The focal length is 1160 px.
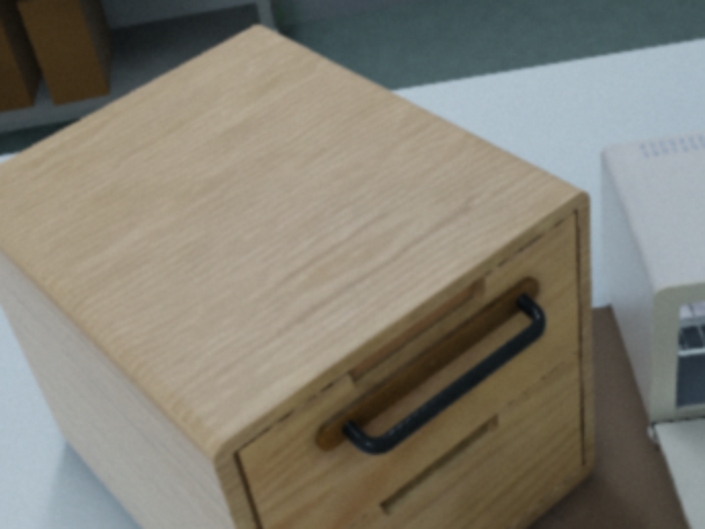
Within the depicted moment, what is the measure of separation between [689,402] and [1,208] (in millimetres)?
627

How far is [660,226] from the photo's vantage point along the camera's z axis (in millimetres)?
1011

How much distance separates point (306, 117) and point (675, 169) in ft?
1.143

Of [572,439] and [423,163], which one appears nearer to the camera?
[423,163]

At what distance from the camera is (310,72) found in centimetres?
101.6

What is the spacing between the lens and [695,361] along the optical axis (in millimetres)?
1094

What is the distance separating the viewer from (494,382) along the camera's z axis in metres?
0.880

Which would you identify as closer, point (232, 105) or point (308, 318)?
point (308, 318)

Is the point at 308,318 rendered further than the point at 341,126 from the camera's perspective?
No

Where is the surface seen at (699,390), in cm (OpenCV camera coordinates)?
(31.4, 11.4, 106.8)

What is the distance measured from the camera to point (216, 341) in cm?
77.7

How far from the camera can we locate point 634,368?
1105 millimetres

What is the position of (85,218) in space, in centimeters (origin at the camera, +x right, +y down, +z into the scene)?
(-21.1, -3.6, 90.4)

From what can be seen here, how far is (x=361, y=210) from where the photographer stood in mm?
860

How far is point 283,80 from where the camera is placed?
39.85 inches

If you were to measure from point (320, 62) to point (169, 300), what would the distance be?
1.020 feet

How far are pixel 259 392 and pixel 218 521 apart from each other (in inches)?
4.36
